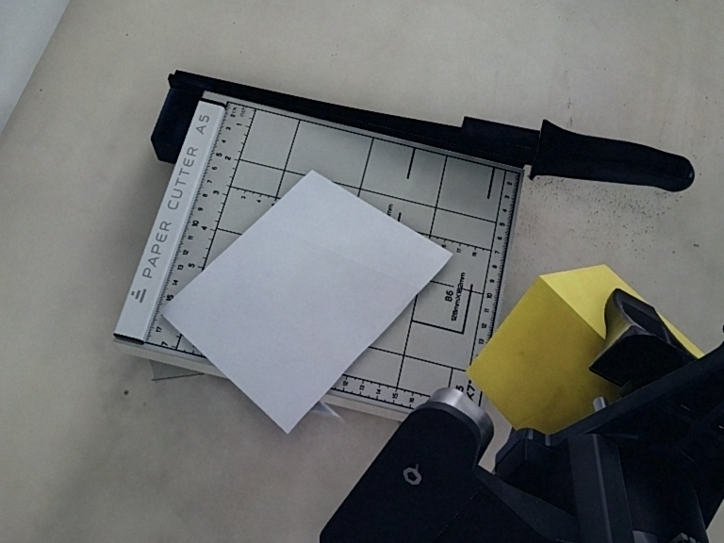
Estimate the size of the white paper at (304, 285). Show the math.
Physical size ≈ 13.8 cm
Opposite edges: (223, 372), (377, 209)
Size in the image = √((377 - 223)² + (372 - 209)²) = 224 px
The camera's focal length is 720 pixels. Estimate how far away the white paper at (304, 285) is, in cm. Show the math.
Depth = focal length × physical size / size in the image = 720 × 13.8 / 224 = 44.4 cm
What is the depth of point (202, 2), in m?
0.540
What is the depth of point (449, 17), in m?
0.555
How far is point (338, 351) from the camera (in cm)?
42.2
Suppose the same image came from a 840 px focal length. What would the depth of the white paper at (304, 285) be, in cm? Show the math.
Depth = focal length × physical size / size in the image = 840 × 13.8 / 224 = 51.8 cm
